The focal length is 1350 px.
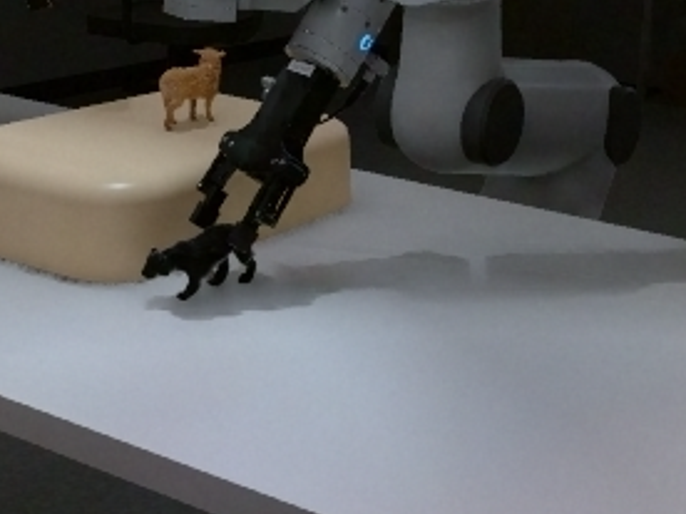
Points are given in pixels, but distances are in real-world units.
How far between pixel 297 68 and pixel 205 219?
0.138m

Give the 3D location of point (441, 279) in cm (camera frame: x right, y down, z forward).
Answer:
(8.0, 1.8, 109.3)

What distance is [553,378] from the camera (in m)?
0.910

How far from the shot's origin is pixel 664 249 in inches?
46.63

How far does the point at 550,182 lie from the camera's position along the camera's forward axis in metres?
1.765

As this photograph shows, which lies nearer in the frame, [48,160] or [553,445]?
[553,445]

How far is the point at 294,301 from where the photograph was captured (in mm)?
1035

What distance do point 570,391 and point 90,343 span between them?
33.0cm

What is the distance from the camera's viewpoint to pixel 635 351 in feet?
3.146

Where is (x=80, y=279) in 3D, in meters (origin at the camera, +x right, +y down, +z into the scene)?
(-0.202, 0.017, 1.060)

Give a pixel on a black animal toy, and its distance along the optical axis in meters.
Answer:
[214,244], 1.025 meters

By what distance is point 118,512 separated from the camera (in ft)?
7.389

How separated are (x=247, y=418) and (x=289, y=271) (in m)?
0.274

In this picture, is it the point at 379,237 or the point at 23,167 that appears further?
the point at 379,237

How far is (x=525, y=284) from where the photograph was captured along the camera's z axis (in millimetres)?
1087

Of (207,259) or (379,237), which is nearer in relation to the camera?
(207,259)

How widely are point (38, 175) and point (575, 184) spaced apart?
888mm

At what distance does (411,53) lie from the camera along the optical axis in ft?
5.023

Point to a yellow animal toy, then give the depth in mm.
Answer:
(207, 68), 1221 mm
